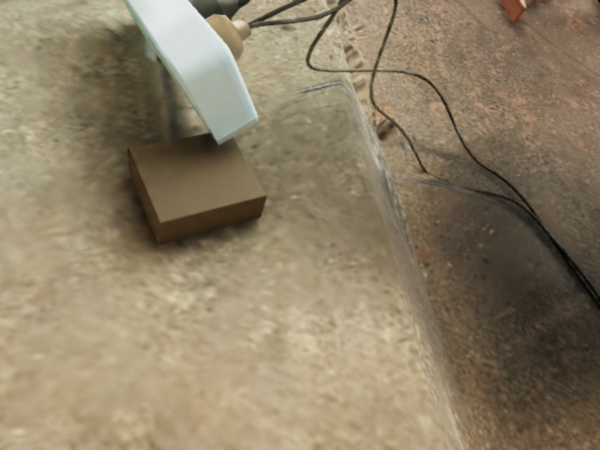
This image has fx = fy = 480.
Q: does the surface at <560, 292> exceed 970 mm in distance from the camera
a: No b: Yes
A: a
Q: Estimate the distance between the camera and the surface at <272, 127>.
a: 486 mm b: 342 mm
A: b
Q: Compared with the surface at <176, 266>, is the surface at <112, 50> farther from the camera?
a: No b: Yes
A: b
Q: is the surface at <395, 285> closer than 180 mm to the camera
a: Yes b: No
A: b
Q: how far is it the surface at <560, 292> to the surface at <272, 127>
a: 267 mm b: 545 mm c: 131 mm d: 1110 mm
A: a
